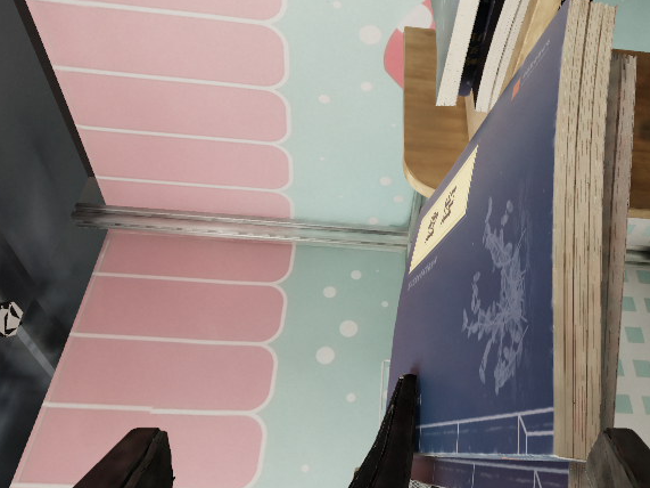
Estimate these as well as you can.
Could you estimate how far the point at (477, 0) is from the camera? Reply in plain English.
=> The point at (477, 0) lies at roughly 12.7in from the camera.
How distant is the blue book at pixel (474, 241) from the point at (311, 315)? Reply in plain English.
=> The blue book at pixel (474, 241) lies at a distance from the point at (311, 315) of about 31.3in.
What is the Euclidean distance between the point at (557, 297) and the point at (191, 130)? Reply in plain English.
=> The 3D distance between the point at (557, 297) and the point at (191, 130) comes to 33.4in.
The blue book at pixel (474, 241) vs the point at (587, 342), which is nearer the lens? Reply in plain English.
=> Out of the blue book at pixel (474, 241) and the point at (587, 342), closest to the camera is the point at (587, 342).
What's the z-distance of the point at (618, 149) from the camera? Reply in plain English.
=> From the look of it, the point at (618, 149) is 6.4in from the camera.
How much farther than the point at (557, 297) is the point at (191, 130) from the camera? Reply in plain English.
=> The depth gap between the point at (557, 297) and the farther point at (191, 130) is 31.1in.
